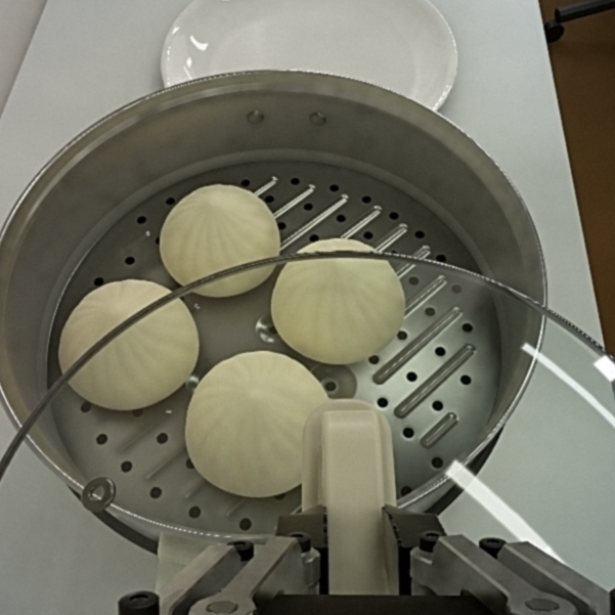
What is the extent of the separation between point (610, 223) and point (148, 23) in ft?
3.825

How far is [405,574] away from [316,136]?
381mm

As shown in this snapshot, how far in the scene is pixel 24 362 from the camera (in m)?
0.401

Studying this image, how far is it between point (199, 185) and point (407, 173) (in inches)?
5.90

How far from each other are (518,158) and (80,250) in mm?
445

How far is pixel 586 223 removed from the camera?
5.201 ft

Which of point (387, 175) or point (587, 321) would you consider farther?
point (587, 321)

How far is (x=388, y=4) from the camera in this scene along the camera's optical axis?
31.93 inches

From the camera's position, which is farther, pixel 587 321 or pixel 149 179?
pixel 587 321

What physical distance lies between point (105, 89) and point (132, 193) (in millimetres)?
330

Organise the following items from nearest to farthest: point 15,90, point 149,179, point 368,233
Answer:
point 149,179 < point 368,233 < point 15,90

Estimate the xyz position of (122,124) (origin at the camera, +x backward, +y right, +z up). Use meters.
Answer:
(-0.445, -0.117, 0.116)

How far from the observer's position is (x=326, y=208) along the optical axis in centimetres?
49.5

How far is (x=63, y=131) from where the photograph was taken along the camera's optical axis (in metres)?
0.734

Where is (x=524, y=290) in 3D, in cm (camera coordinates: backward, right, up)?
(-39.5, 12.2, 1.0)

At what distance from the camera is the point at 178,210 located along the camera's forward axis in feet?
1.461

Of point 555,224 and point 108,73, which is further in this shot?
point 108,73

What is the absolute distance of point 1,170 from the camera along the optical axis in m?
0.708

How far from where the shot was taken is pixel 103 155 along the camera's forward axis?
45.0cm

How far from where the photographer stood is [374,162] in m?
0.499

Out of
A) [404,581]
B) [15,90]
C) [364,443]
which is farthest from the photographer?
[15,90]

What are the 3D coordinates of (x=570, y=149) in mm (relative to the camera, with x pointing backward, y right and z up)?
(-1701, 639, 383)

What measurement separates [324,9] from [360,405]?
2.211 ft
